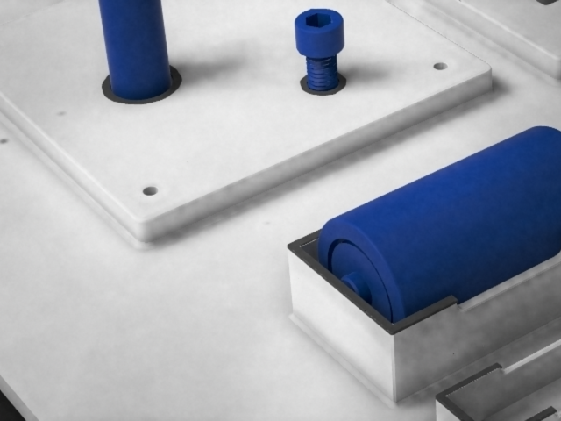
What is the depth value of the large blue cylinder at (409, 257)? 364mm.
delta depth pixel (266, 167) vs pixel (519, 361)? 69mm.
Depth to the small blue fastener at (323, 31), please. 447mm.
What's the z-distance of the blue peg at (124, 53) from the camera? 455mm.
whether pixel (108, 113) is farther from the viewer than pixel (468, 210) Yes.
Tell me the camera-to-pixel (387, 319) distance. 362mm.
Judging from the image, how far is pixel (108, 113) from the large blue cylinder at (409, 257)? 124mm.
